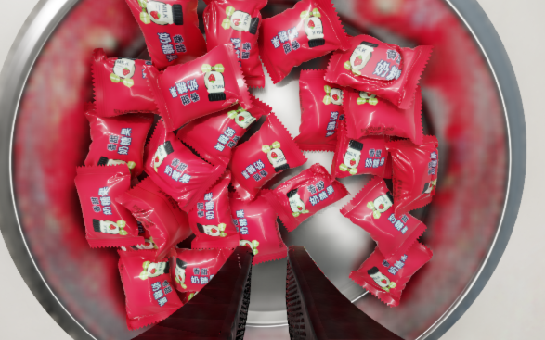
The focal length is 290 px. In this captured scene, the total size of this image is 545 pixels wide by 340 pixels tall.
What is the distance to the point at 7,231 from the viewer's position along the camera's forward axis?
125 millimetres

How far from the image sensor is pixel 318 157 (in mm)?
158

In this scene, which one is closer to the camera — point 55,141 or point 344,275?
point 55,141

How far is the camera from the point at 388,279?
0.161 meters

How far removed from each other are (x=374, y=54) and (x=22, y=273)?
0.613 ft

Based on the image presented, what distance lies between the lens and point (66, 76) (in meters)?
0.121

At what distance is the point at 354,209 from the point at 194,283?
0.315 ft

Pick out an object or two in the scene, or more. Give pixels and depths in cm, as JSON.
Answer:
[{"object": "red candy", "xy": [369, 57], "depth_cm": 12.9}]

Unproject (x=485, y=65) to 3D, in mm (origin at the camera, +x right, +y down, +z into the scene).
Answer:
(87, -43, 115)

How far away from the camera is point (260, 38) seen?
5.39 inches

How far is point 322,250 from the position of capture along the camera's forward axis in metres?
0.174

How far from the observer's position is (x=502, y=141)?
0.124 meters

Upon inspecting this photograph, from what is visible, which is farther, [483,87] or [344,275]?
[344,275]

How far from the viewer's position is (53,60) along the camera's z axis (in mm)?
113

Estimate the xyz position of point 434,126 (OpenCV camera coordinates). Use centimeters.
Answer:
(8.7, -2.3, 15.0)

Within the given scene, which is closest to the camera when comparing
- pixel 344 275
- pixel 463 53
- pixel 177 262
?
pixel 463 53

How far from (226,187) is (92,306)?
8.9 centimetres

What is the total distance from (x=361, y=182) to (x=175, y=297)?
123mm
